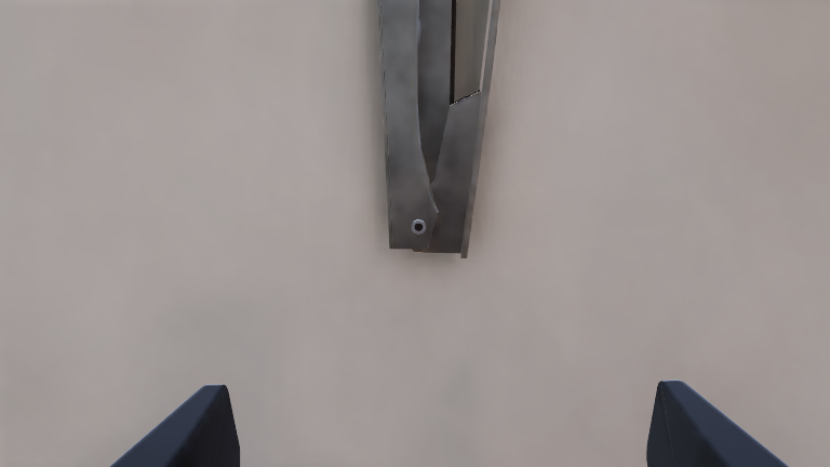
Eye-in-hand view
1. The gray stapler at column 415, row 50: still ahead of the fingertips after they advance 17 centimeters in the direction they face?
no
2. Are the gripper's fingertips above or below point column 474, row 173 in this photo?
below
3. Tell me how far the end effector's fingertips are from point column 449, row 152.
approximately 8.4 centimeters
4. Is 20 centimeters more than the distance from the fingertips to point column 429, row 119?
yes
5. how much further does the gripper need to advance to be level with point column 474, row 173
approximately 8.1 centimeters
